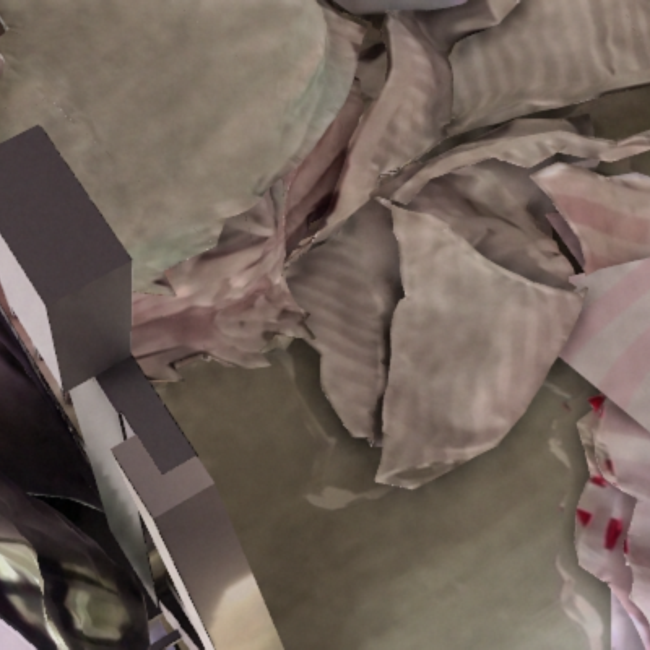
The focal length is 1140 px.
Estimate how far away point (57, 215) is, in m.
0.194
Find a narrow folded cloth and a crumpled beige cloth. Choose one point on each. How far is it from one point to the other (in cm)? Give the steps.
Narrow folded cloth: at (413, 114), depth ≈ 62.1 cm
Crumpled beige cloth: at (442, 301), depth ≈ 59.6 cm
Difference across the image ≈ 10.3 cm
Depth difference = 62.1 − 59.6 = 2.5 cm
Total distance = √(difference across the image² + depth difference²) = √(10.3² + 2.5²) = 10.6 cm
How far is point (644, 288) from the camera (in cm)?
59.9
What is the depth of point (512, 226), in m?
0.625
